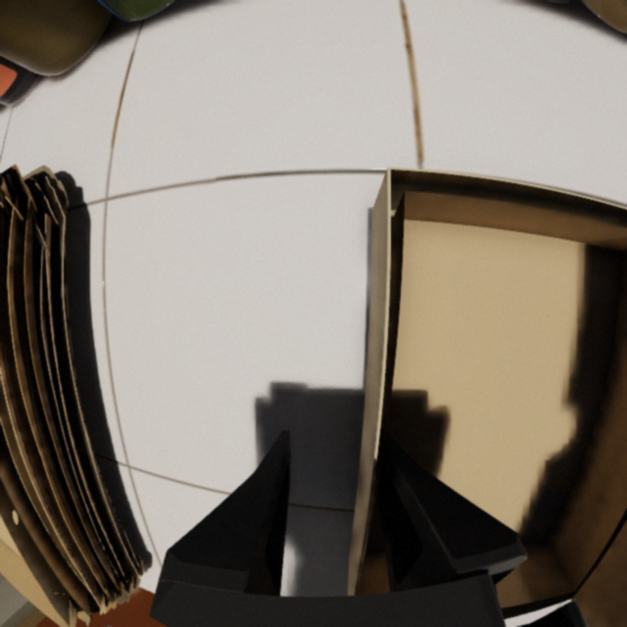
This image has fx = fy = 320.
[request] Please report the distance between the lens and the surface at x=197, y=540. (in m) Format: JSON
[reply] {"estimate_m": 0.057}
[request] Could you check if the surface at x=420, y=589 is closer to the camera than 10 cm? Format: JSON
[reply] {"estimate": true}
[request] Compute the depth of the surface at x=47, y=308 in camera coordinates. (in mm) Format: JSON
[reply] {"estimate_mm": 185}
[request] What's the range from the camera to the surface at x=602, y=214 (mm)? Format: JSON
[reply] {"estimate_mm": 94}
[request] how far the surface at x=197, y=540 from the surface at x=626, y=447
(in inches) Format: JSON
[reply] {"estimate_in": 8.1}
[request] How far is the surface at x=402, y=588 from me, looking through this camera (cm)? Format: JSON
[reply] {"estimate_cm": 7.5}
